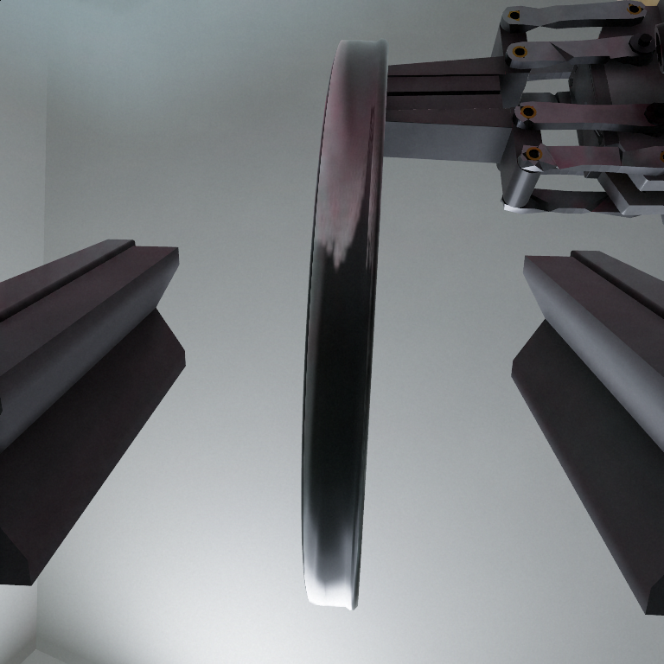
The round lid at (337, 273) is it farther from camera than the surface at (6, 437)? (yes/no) Yes.
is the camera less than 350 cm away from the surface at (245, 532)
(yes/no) Yes.
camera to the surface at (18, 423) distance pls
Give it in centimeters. Estimated at 6.2 cm.
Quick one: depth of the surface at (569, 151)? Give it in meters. 0.238 m.
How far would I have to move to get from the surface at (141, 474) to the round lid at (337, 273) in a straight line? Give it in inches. Close to 62.9 in.
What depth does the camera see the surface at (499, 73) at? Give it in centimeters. 25.9 cm.
